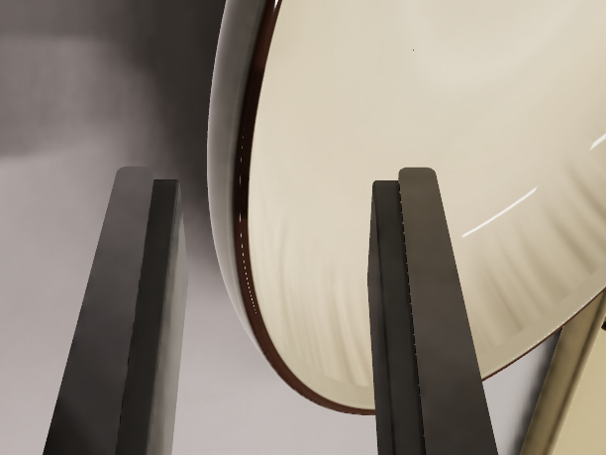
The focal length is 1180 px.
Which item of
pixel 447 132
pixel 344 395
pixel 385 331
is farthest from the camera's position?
pixel 447 132

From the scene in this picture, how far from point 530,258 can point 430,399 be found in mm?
143

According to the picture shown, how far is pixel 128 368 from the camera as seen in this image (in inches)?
4.62

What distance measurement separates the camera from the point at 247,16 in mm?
130

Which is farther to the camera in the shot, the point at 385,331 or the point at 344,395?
the point at 344,395

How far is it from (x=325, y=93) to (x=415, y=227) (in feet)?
0.200

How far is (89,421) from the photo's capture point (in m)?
0.112

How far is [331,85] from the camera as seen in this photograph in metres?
0.187

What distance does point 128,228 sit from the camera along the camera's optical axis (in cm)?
13.1

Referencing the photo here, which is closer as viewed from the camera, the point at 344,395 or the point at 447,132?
the point at 344,395

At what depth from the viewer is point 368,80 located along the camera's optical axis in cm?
19.4

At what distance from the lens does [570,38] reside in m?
0.238

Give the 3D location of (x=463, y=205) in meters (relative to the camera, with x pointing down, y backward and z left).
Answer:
(-0.005, -0.242, -0.033)

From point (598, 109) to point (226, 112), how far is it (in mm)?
144

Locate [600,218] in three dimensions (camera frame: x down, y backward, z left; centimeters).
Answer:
(-0.2, -26.0, -6.6)

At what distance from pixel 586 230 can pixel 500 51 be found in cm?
5.7

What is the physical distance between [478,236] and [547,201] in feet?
0.068

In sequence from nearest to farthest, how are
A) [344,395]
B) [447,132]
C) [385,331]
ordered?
[385,331] < [344,395] < [447,132]

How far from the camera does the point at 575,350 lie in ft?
1.119

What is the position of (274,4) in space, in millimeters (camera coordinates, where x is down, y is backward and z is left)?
(-24, -127, 3)

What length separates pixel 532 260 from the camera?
253 millimetres

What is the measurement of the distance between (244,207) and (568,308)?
128 millimetres
